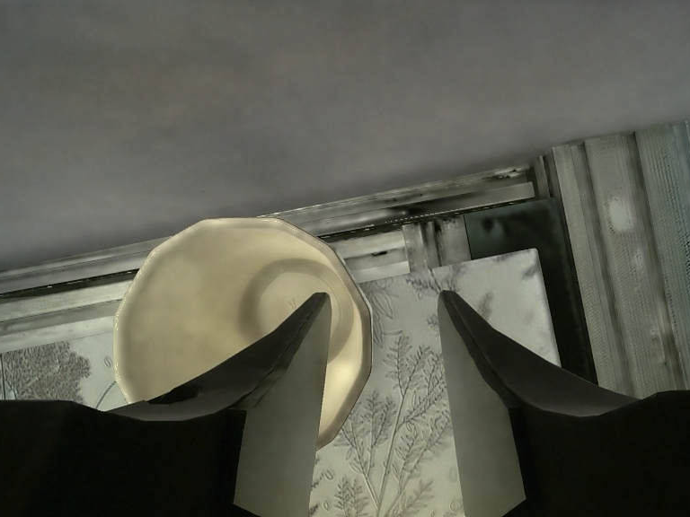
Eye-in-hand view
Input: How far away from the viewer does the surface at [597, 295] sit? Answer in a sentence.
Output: Looking through the camera, the surface at [597, 295] is about 254 millimeters away.
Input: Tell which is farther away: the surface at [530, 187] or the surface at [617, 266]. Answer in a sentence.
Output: Of the surface at [530, 187] and the surface at [617, 266], the one sitting further away is the surface at [530, 187].
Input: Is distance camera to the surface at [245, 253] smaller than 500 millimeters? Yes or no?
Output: yes
